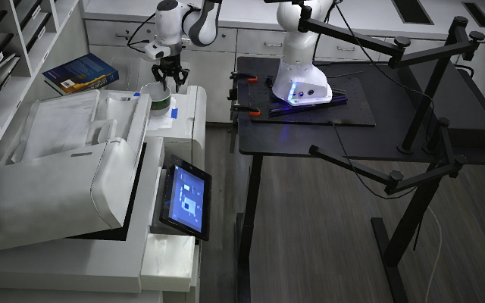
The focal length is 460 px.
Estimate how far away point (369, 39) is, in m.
1.066
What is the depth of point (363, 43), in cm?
107.1
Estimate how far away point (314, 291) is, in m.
2.432
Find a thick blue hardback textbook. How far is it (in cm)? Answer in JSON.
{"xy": [85, 67], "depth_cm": 195.6}
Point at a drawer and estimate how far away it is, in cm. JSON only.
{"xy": [244, 37], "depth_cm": 279.8}
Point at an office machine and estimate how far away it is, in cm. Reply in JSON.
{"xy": [78, 195], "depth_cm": 113.6}
